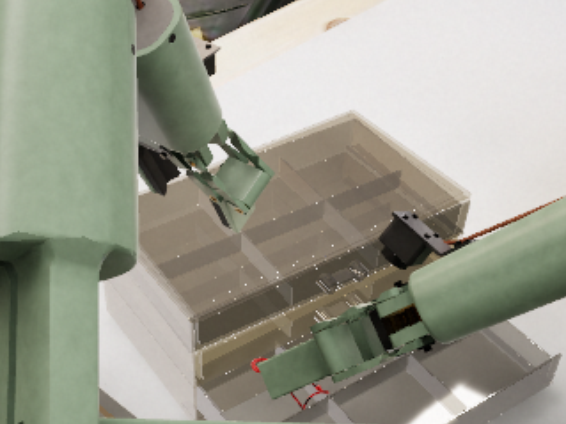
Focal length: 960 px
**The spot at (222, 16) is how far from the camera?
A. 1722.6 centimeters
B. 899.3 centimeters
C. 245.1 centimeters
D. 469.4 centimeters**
C

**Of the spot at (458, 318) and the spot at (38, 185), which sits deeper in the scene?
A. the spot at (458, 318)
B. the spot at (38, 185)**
A

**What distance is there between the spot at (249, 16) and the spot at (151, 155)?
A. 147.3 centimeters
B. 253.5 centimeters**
A

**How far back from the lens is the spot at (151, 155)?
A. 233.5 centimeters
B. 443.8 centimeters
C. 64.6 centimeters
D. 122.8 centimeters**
C

